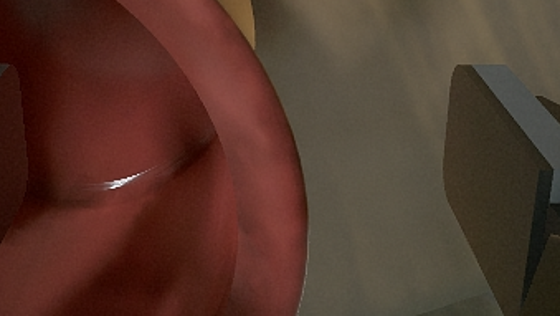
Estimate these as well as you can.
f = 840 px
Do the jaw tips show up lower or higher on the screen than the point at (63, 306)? higher
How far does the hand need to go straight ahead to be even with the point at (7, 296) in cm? 1.0
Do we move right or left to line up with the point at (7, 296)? left
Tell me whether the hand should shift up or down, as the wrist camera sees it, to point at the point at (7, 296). down
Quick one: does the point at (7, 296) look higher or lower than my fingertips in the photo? lower
